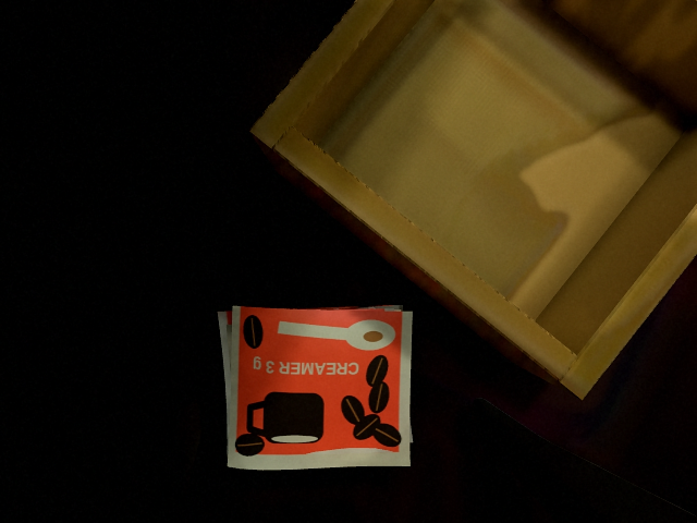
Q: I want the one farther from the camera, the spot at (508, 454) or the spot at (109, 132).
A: the spot at (109, 132)
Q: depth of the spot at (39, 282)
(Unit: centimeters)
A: approximately 17.8 cm
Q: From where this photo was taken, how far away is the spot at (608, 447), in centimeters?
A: approximately 17.9 cm
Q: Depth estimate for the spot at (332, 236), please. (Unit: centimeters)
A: approximately 17.9 cm
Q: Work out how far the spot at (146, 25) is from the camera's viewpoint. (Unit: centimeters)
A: approximately 18.0 cm
